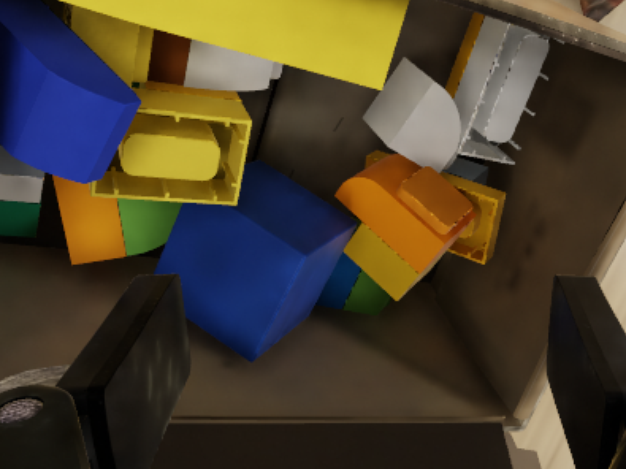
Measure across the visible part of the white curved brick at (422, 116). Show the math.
Real size ≈ 3.2 cm
Edge pixels: (398, 153), (443, 87)
Size in pixels = sqrt((443 - 398)^2 + (153 - 87)^2) = 80 px
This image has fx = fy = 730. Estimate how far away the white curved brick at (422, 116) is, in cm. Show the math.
Depth = focal length * real size / size in pixels = 730 * 3.2 / 80 = 29.2 cm
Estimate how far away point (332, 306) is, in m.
0.329
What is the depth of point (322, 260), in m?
0.284
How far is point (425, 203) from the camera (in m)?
0.288
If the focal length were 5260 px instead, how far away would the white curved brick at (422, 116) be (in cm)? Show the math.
Depth = focal length * real size / size in pixels = 5260 * 3.2 / 80 = 210.4 cm
